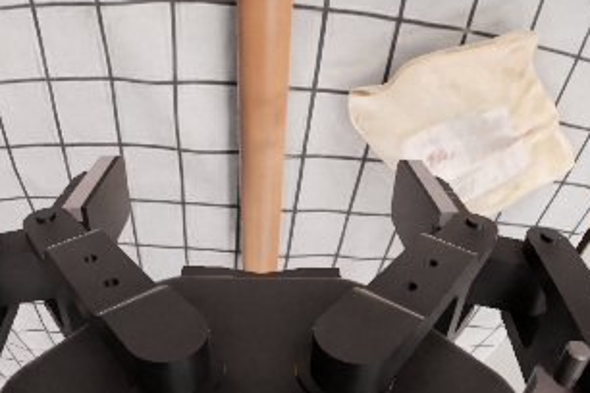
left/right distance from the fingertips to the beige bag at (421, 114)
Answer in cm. 8 centimetres to the right.
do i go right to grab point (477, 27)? Yes.
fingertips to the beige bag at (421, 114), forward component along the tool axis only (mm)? Approximately 88 millimetres.
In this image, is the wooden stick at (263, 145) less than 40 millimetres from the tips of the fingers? No.
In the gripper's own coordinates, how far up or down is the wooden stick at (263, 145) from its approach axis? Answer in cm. 3 centimetres down.
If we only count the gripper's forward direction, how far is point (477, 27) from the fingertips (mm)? Approximately 102 millimetres.
